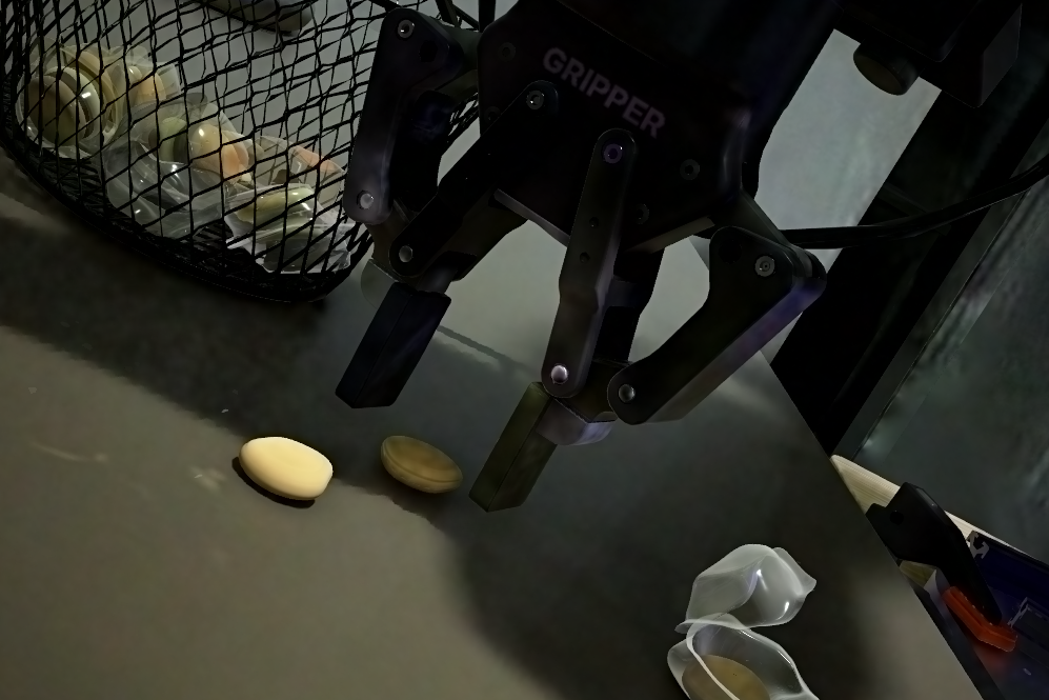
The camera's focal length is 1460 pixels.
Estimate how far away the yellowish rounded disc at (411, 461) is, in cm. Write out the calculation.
Real size ≈ 2.4 cm
Edge pixels: (381, 446), (459, 485)
Size in the image = √((459 - 381)² + (485 - 446)²) = 87 px
Depth = focal length · real size / size in the image = 1460 · 2.4 / 87 = 40.3 cm
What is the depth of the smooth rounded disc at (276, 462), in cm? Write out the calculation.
Real size ≈ 2.2 cm
Edge pixels: (243, 446), (325, 487)
Size in the image = √((325 - 243)² + (487 - 446)²) = 92 px
Depth = focal length · real size / size in the image = 1460 · 2.2 / 92 = 34.9 cm
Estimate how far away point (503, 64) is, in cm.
38.2
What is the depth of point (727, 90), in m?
0.348
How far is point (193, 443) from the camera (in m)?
0.356
